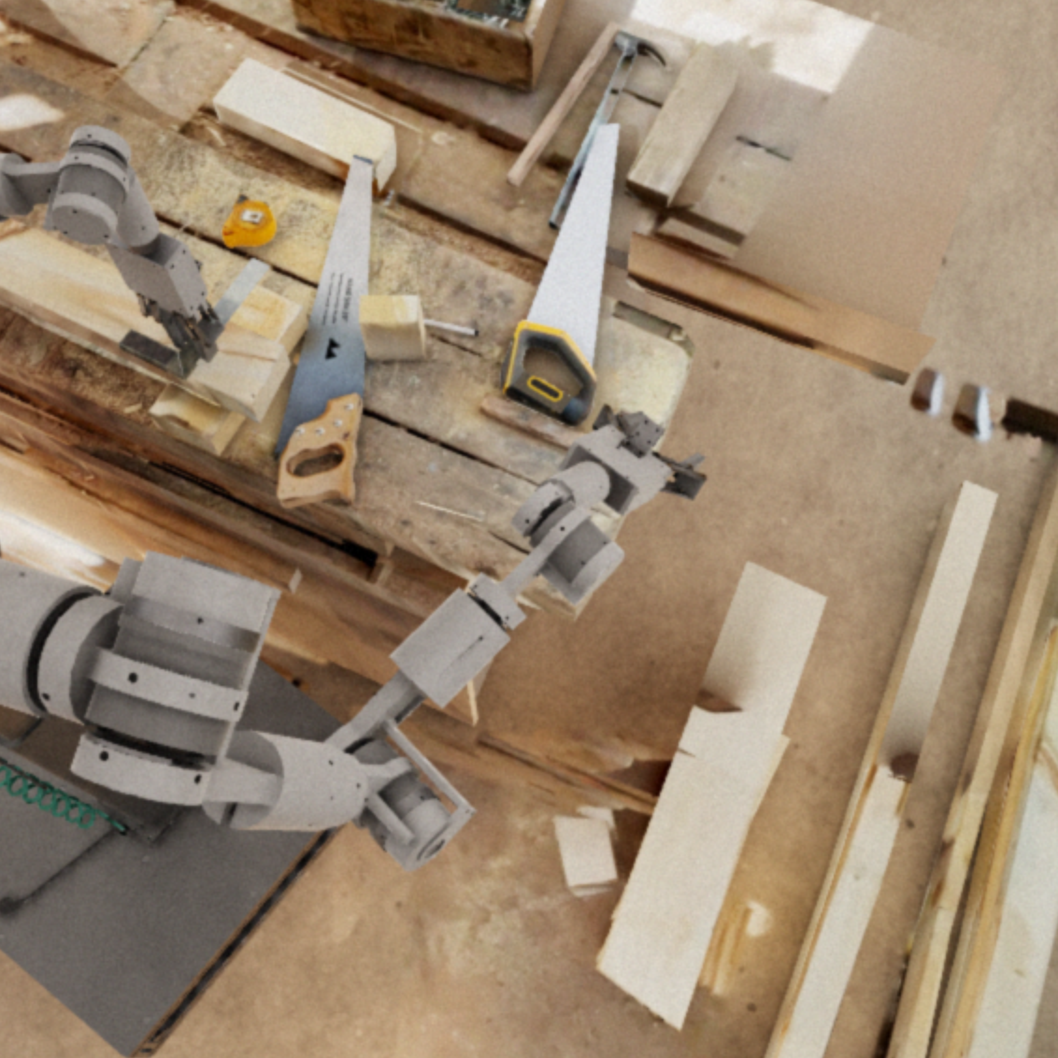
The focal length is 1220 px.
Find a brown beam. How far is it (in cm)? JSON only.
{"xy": [860, 343], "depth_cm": 179.1}
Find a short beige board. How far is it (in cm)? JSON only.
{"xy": [677, 146], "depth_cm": 188.5}
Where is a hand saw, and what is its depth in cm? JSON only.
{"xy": [320, 414], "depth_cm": 169.8}
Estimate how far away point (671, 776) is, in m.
2.195
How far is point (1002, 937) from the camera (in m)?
2.217
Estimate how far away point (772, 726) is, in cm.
223.3
